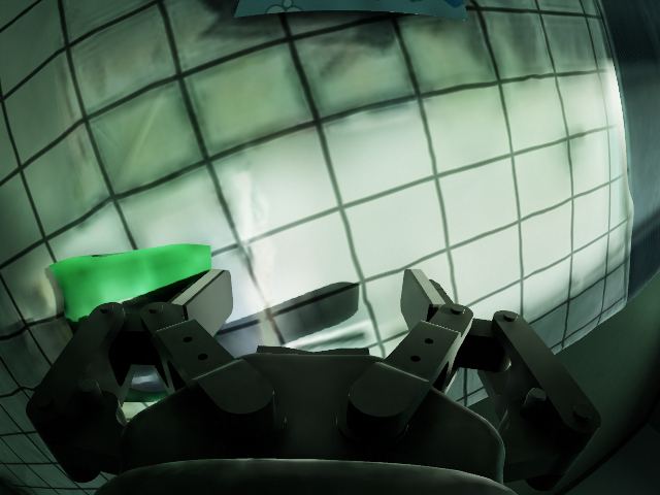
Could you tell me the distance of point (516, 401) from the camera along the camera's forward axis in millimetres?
72

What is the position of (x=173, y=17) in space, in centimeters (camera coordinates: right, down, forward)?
(-6.5, -9.5, 10.3)

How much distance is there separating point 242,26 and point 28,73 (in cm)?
10.8

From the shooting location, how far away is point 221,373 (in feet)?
0.205

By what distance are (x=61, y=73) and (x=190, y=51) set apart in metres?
0.064

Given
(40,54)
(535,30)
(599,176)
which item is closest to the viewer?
(40,54)

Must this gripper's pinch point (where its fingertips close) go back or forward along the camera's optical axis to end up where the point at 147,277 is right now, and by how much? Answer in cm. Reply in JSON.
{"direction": "back", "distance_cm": 2.1}

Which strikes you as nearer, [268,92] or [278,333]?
[268,92]

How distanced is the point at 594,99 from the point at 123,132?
26.1 centimetres

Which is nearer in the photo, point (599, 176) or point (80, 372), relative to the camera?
point (80, 372)

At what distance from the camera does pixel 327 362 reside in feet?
0.267

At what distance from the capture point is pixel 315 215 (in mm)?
144

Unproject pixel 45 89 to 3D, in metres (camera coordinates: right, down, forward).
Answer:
(-0.129, -0.072, 0.099)

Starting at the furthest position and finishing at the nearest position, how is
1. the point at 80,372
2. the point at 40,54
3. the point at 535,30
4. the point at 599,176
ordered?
the point at 599,176 → the point at 535,30 → the point at 40,54 → the point at 80,372

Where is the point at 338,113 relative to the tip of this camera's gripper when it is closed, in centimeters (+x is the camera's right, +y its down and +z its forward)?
(1.0, -7.2, -2.4)

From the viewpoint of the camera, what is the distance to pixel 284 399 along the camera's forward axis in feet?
0.222

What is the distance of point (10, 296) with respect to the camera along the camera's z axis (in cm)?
12.3

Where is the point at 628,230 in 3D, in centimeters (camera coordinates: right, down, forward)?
(24.4, -1.4, 19.3)

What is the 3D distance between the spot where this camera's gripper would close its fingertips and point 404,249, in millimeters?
46

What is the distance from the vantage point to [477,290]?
0.173 m

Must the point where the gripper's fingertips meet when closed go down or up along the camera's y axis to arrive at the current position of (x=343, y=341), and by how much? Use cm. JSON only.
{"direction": "down", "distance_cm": 3.2}

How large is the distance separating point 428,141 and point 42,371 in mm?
254

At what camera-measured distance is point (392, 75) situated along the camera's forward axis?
0.421 ft

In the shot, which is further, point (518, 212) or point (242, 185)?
point (518, 212)

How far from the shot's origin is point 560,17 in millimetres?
129

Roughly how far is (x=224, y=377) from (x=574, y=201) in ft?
0.696

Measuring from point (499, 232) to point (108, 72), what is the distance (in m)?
0.206
